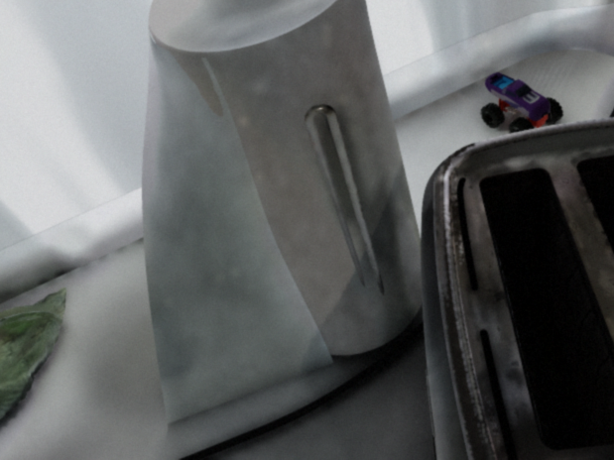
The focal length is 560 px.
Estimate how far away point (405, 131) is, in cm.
62.0
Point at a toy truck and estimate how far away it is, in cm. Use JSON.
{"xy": [507, 88], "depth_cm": 56.0}
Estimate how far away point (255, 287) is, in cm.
37.1
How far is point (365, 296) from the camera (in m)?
0.380
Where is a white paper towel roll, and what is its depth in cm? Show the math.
Pixel: (241, 283)
Edge pixels: (141, 191), (399, 149)
Apparent size = √((399 − 141)² + (191 − 149)²) = 261 px
Physical size ≈ 16.4 cm
Distance = focal length × physical size / apparent size = 560 × 16.4 / 261 = 35.2 cm
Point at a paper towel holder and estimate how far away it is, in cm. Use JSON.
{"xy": [314, 135], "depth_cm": 28.1}
